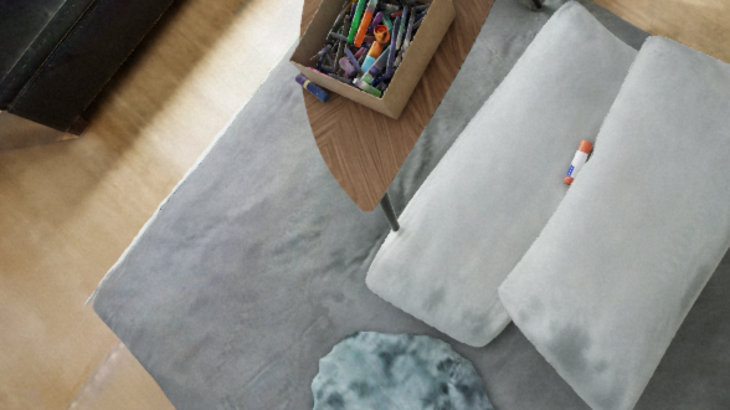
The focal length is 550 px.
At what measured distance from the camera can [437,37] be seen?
1.012m

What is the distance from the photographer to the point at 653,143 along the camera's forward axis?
1.065 meters

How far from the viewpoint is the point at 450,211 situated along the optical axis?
4.292 ft

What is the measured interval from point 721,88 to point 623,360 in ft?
1.922

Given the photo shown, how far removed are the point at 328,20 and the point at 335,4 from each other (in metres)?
0.033

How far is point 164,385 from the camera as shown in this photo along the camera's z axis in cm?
167.0

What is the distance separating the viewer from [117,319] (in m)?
1.780

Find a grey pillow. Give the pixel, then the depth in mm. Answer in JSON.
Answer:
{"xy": [600, 252], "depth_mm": 1088}

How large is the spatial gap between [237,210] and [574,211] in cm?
97.7

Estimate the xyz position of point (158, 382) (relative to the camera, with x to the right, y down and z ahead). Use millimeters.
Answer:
(-615, 529, 1686)

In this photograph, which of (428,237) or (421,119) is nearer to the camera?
(421,119)

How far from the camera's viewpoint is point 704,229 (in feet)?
3.404

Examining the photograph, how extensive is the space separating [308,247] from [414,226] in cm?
35.7

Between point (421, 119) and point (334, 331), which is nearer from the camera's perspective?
point (421, 119)

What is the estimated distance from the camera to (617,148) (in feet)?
3.591

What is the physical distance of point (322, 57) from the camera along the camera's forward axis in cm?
105.9

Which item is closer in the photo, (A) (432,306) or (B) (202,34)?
(A) (432,306)

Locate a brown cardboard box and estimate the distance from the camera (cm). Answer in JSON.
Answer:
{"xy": [319, 32], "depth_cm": 104.2}

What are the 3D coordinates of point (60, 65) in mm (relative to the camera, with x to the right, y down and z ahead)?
(-1174, -540, 2206)
